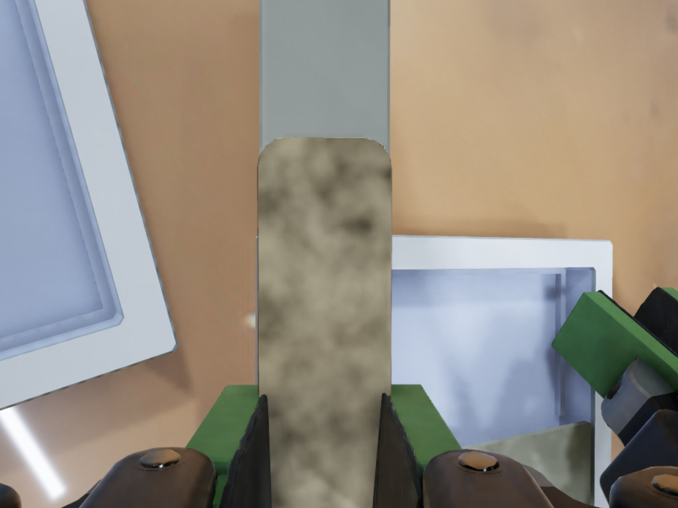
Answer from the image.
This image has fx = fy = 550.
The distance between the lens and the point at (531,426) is 0.186 meters.
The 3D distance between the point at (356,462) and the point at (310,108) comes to 0.063 meters.
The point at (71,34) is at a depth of 0.105 meters.
